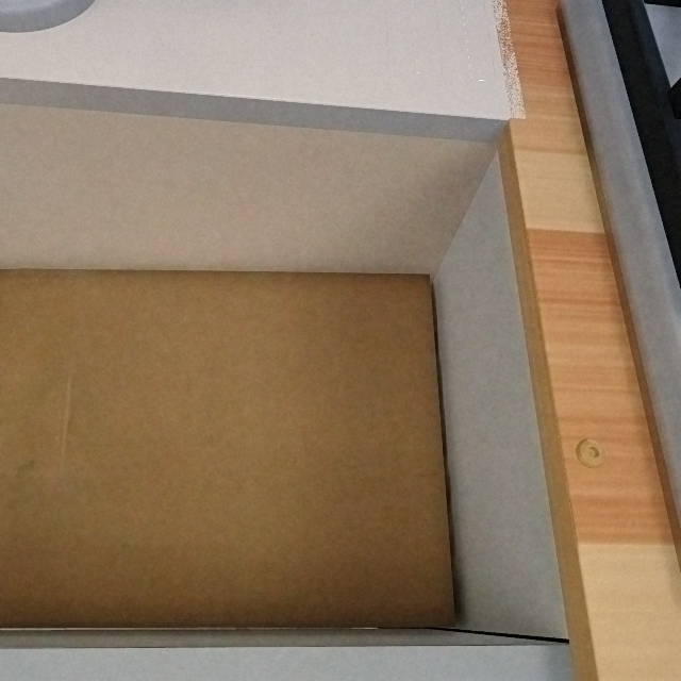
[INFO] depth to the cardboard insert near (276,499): 23.0 centimetres.
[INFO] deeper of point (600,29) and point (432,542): Point (432,542).
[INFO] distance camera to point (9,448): 23.5 centimetres.
